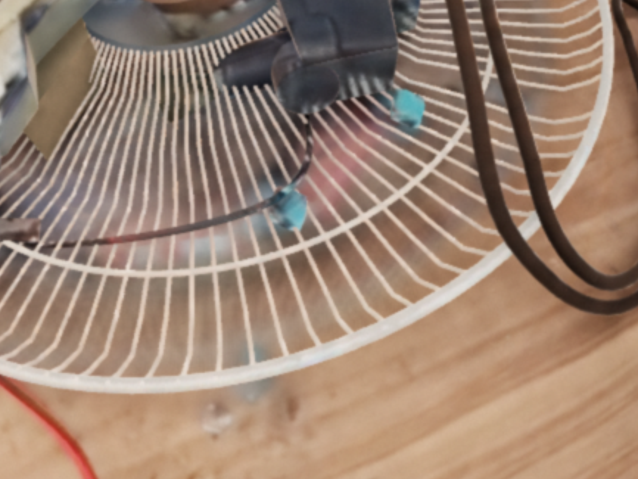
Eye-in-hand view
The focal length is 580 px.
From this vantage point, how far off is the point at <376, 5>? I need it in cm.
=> 19.8
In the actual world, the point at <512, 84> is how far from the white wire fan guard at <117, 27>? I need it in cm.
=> 14.1
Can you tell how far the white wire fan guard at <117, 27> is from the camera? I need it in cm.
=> 20.1
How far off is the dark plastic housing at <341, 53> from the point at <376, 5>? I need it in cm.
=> 2.7
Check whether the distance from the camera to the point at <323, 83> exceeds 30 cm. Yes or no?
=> no
